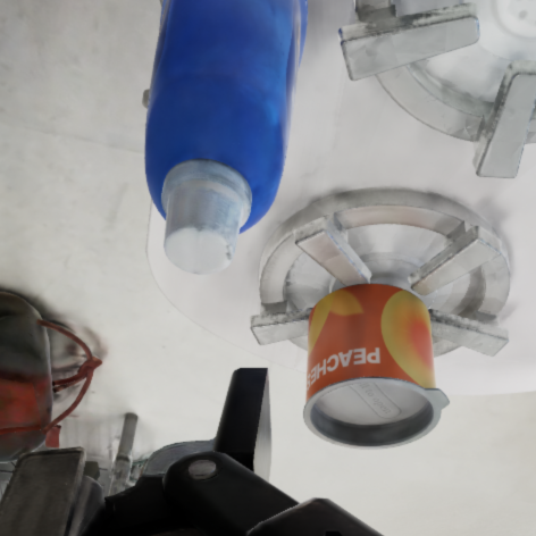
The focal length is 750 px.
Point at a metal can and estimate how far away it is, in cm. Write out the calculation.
Pixel: (362, 316)
Endpoints: (307, 346), (431, 332)
Apparent size = √((431 - 307)² + (346 - 332)²) = 125 px
True size ≈ 6.1 cm
Depth = focal length × true size / apparent size = 750 × 6.1 / 125 = 36.6 cm
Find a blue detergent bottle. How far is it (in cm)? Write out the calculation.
Pixel: (217, 90)
Endpoints: (153, 61), (296, 85)
Apparent size = √((296 - 153)² + (85 - 61)²) = 145 px
True size ≈ 4.3 cm
Depth = focal length × true size / apparent size = 750 × 4.3 / 145 = 22.2 cm
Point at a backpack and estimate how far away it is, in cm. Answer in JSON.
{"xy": [0, 404], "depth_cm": 108.3}
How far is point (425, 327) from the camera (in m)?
0.369
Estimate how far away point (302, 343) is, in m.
0.431
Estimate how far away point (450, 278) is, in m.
0.363
